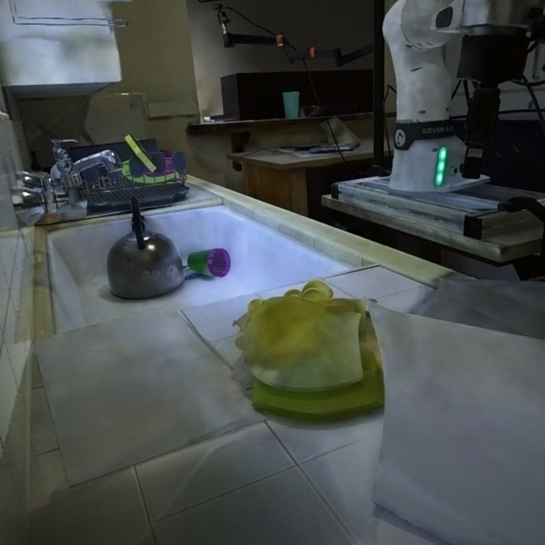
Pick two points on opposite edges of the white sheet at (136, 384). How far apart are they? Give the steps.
Real size ≈ 16.4 cm
Edge pixels: (51, 413), (217, 357)
Size in pixels = √((217 - 51)² + (413 - 357)²) = 175 px
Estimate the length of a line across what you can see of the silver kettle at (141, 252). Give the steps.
Real size ≈ 25.1 cm
Edge pixels: (133, 195), (149, 299)
Size in pixels = √((149 - 133)² + (299 - 195)²) = 105 px
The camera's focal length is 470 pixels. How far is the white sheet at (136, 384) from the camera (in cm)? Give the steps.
Depth = focal length · real size / size in pixels = 470 · 16.4 / 175 = 44.0 cm
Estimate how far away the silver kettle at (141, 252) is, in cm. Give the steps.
Depth = focal length · real size / size in pixels = 470 · 25.1 / 105 = 112.4 cm
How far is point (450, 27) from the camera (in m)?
0.578
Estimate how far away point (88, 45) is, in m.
1.298
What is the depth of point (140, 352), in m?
0.520
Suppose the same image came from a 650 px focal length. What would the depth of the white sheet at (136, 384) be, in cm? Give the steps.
Depth = focal length · real size / size in pixels = 650 · 16.4 / 175 = 60.9 cm
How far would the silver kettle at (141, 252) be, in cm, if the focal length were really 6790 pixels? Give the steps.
Depth = focal length · real size / size in pixels = 6790 · 25.1 / 105 = 1623.1 cm
